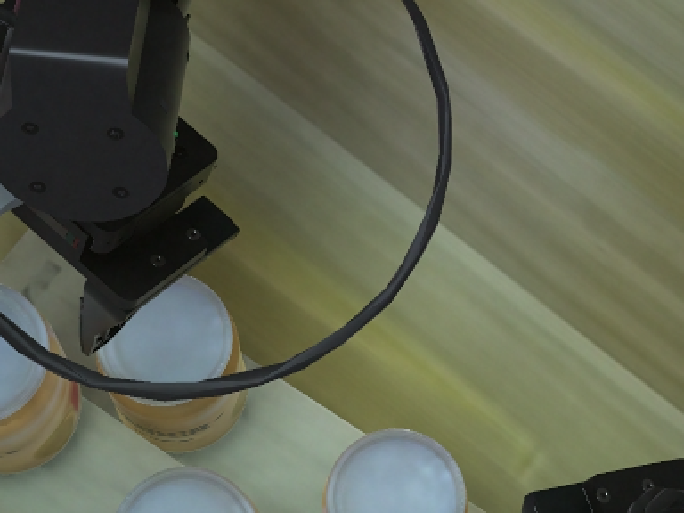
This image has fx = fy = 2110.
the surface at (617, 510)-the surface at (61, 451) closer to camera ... The surface at (617, 510).
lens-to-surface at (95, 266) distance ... 762 mm.
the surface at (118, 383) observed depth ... 719 mm.
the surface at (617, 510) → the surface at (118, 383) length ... 173 mm.
